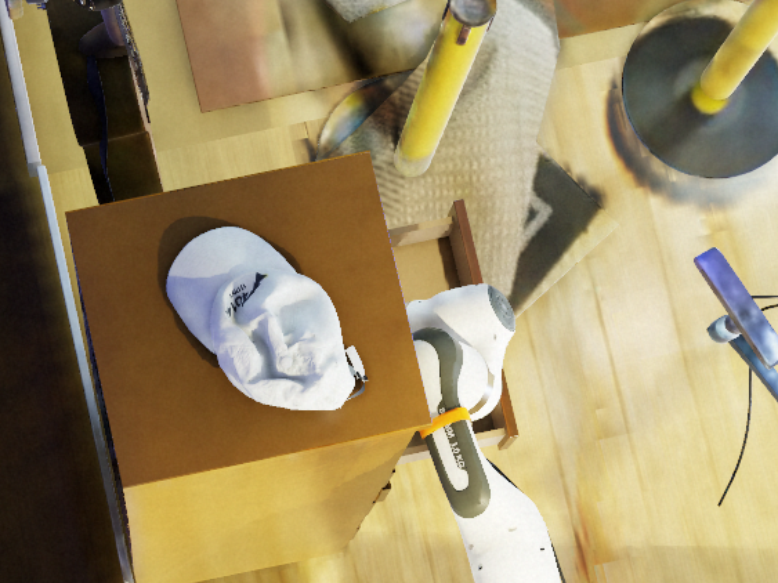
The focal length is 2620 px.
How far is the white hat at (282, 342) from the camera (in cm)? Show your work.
Real size ≈ 28.8 cm
Edges: (197, 236), (335, 408)
Apparent size = √((335 − 197)² + (408 − 236)²) = 221 px
Distance from the camera = focal length × real size ÷ apparent size = 2620 × 28.8 ÷ 221 = 341.4 cm
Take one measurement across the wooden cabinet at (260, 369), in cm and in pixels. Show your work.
Real size ≈ 41.0 cm
Edges: (98, 403), (412, 339)
Apparent size = √((412 − 98)² + (403 − 339)²) = 320 px
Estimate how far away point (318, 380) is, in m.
3.251
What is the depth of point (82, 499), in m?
4.802
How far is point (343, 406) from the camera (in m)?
3.337
